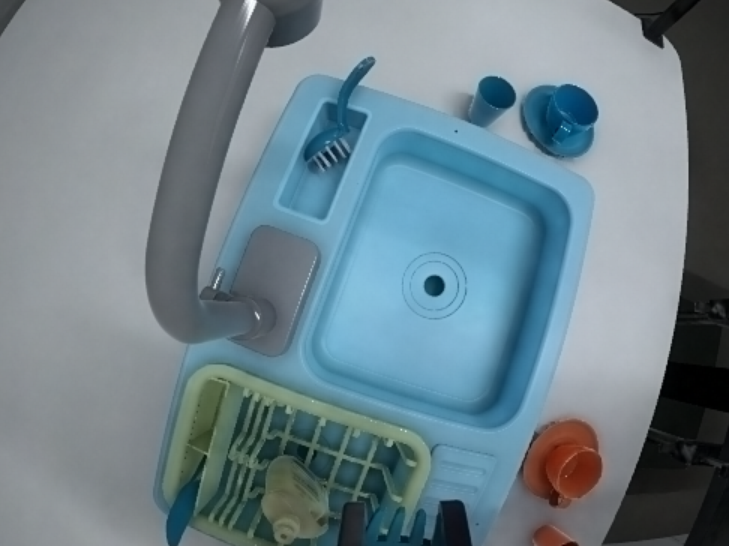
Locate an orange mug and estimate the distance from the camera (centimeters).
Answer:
(564, 468), 34.3 centimeters

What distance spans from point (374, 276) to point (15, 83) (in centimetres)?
65.6

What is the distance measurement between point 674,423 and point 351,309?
114.7 cm

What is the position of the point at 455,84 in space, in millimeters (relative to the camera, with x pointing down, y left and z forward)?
(-214, -101, 385)

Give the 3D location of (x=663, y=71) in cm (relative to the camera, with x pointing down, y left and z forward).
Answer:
(-32.1, -47.3, 40.5)

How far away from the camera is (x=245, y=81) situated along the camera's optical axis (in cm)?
9.1

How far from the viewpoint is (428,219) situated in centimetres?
32.7

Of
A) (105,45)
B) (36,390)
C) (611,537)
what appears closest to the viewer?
(36,390)

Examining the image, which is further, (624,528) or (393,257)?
(624,528)

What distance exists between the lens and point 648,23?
16.16 inches

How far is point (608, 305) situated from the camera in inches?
14.47

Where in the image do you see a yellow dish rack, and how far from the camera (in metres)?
[198, 417], 0.254 metres

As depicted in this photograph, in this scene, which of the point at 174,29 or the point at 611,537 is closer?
the point at 174,29

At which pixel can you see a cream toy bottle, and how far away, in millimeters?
[305, 512], 225 millimeters

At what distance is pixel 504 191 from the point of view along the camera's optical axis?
1.041 feet

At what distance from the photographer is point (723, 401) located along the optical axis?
0.371 meters

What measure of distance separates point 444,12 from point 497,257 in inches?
12.86

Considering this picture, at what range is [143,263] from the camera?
0.356m

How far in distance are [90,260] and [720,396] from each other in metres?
0.890

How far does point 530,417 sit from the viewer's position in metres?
0.255
